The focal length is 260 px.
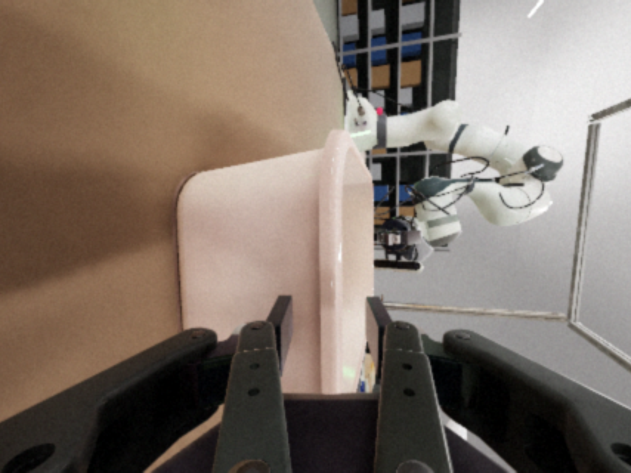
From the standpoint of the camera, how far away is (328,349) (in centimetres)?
15.7

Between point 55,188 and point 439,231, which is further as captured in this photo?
point 439,231

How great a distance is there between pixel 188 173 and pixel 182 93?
6.6 cm

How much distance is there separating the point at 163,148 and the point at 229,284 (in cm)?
11.8

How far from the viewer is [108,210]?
0.171 meters

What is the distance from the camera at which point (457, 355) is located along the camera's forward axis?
8.0 centimetres

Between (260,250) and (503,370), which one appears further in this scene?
(260,250)

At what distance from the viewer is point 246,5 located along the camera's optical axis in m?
0.318

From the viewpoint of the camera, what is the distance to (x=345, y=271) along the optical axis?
463 mm

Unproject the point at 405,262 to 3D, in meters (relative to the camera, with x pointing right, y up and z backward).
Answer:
(0.216, -0.061, -0.606)

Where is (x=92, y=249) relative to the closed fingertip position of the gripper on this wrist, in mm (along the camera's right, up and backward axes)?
(-141, 33, -23)

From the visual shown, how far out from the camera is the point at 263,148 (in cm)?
36.4

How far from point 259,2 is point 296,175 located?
12.76 inches

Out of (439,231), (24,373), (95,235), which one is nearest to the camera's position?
(24,373)

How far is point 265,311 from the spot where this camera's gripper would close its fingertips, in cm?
6.8

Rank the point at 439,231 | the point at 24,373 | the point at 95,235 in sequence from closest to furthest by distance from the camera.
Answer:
the point at 24,373 < the point at 95,235 < the point at 439,231

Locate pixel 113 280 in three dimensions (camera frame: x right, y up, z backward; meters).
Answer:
(-0.130, -0.028, -0.174)

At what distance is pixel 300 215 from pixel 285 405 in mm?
126

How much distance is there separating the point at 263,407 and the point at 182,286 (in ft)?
0.639

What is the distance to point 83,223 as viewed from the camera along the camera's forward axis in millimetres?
157

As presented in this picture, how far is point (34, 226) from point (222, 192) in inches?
3.88

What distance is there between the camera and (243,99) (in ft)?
1.031

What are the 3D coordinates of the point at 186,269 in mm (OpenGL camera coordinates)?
(-103, -27, -216)

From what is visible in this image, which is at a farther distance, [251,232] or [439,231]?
[439,231]

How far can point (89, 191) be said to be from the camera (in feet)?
0.526

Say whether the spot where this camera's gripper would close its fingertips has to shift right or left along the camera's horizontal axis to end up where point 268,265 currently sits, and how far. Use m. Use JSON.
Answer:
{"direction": "left", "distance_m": 0.041}

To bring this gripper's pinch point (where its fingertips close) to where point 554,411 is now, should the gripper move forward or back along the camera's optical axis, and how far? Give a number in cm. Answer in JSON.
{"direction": "back", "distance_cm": 8.3}
